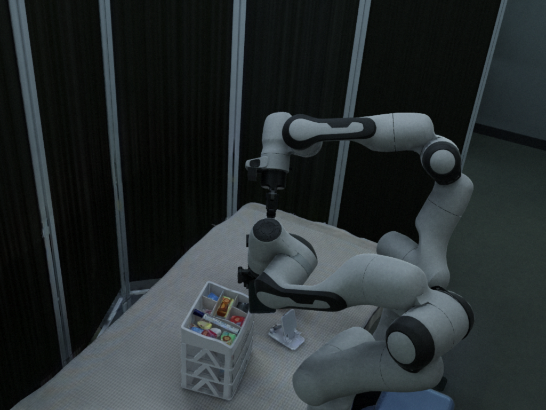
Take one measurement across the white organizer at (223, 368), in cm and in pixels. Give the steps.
Real span ≈ 31.3 cm
Edge pixels: (201, 392), (229, 288)
Apparent span = √((229 − 201)² + (392 − 288)²) = 108 px
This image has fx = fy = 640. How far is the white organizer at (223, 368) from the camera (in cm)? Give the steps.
Depth = focal length × real span ÷ apparent span = 640 × 31.3 ÷ 108 = 185.5 cm
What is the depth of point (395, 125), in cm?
180.5
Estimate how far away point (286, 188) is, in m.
3.137
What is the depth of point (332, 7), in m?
2.717
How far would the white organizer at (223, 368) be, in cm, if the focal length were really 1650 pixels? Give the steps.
Depth = focal length × real span ÷ apparent span = 1650 × 31.3 ÷ 108 = 478.2 cm
